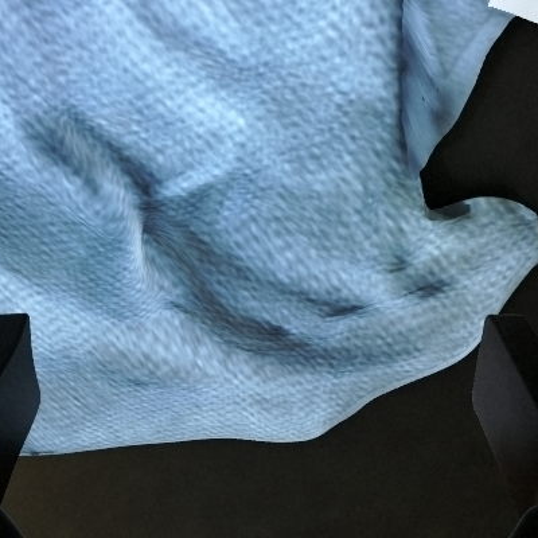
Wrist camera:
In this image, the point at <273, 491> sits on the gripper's right.
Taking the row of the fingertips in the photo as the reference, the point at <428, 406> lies below it.
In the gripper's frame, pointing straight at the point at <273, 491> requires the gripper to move down.
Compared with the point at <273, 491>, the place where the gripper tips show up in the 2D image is higher.
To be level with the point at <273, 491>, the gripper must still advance 23 centimeters.
